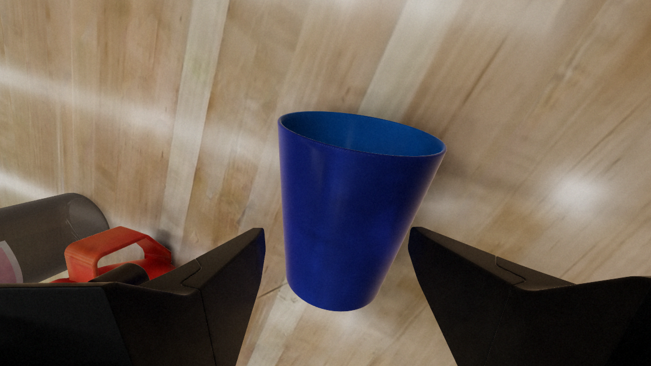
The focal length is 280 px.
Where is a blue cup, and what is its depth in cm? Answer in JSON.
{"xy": [375, 202], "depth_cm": 11.7}
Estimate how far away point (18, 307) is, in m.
0.036
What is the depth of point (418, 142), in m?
0.158
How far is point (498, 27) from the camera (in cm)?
14.2
